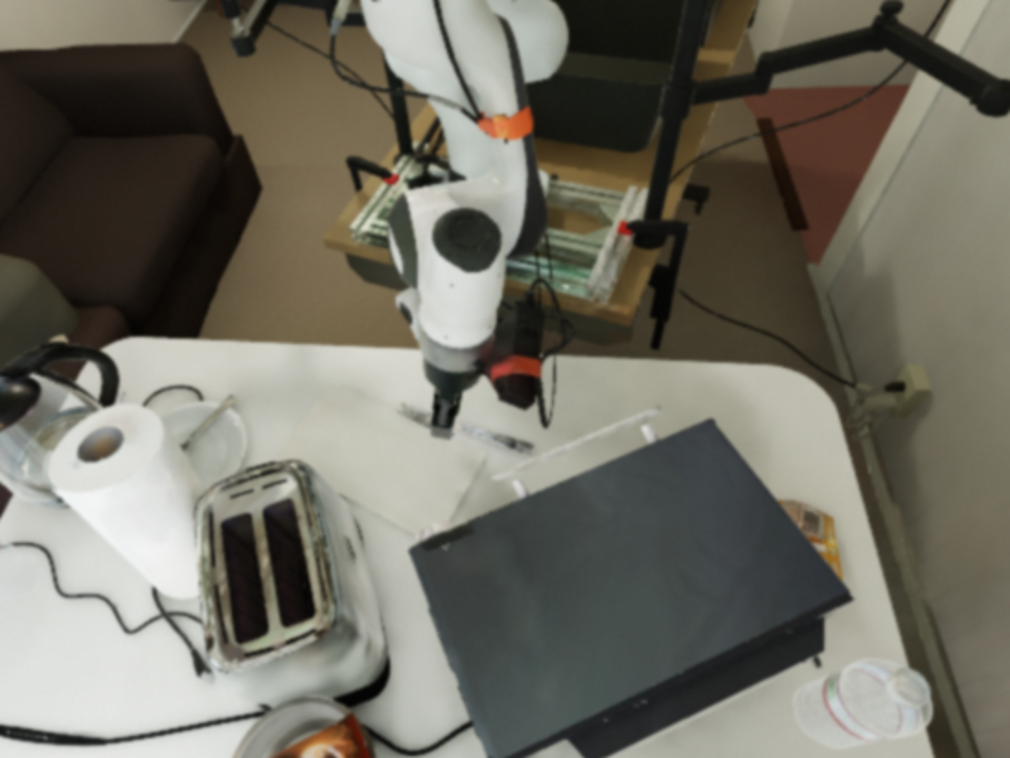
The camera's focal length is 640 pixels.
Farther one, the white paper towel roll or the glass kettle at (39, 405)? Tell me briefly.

Farther: the glass kettle

